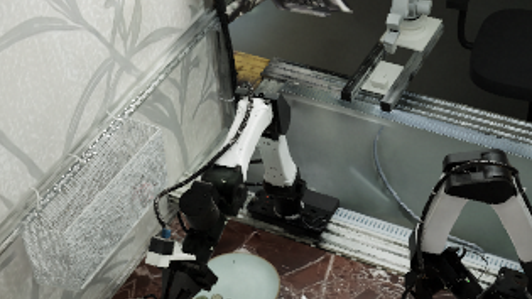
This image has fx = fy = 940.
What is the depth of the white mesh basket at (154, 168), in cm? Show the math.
Actual size ~ 38.9 cm
Opposite edges: (33, 276), (153, 126)
Size in pixels = sqrt((153 - 33)**2 + (276 - 126)**2) = 192 px
Depth = focal length * actual size / size in pixels = 940 * 38.9 / 192 = 190.4 cm
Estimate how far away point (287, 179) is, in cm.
207.9
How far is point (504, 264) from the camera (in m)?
2.12
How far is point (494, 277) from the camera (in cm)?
209.2
